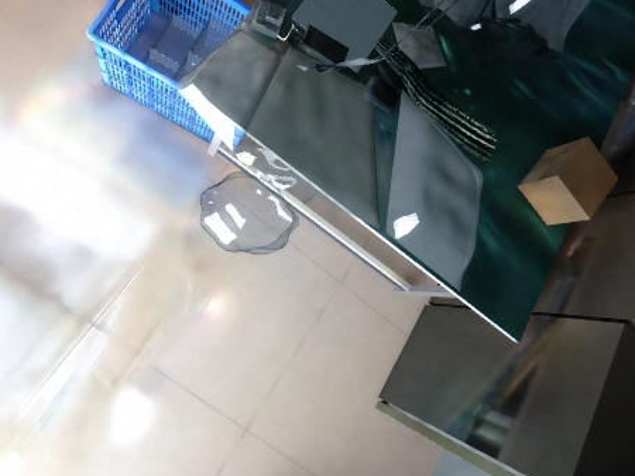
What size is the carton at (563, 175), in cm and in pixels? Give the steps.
Actual size: about 29.9 cm
Edges: (546, 152), (592, 214)
Size in pixels = sqrt((592 - 546)^2 + (214 - 152)^2) = 77 px
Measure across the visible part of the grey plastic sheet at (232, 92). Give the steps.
Actual size: about 30.8 cm
Edges: (203, 119), (277, 52)
Size in pixels = sqrt((277 - 203)^2 + (119 - 52)^2) = 100 px
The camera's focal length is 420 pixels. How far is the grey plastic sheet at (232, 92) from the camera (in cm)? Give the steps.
Depth = focal length * actual size / size in pixels = 420 * 30.8 / 100 = 129.4 cm
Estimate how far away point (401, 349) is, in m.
2.157
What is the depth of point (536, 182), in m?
1.500
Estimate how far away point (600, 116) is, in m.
1.783
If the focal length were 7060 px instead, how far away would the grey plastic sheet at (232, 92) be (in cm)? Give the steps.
Depth = focal length * actual size / size in pixels = 7060 * 30.8 / 100 = 2174.5 cm
